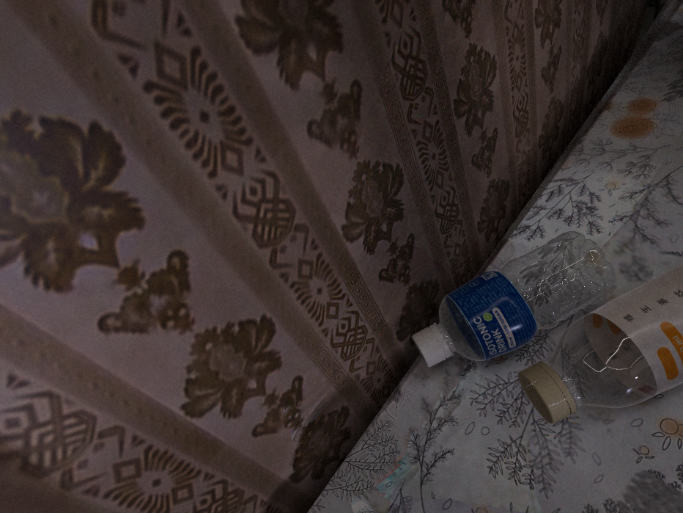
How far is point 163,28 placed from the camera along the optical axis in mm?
162

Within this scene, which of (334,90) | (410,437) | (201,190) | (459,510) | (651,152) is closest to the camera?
(201,190)

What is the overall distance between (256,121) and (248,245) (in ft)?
0.211

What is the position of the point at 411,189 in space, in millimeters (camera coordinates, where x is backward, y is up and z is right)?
(-318, 51, 53)

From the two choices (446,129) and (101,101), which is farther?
(446,129)

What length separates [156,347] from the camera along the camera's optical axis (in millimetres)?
204

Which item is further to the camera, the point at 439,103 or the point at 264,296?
the point at 439,103

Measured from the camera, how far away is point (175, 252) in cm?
19.5

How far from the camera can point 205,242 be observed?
205mm

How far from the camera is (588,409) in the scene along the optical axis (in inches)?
12.08

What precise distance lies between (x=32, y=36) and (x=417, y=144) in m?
0.233

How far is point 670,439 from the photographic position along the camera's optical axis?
279mm

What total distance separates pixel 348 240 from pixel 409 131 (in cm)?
9.0

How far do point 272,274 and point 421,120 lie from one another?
158 millimetres

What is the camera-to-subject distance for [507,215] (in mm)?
470

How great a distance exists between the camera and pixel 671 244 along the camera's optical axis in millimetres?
365

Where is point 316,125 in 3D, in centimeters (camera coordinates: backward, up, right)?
(-23.3, 7.3, -1.4)
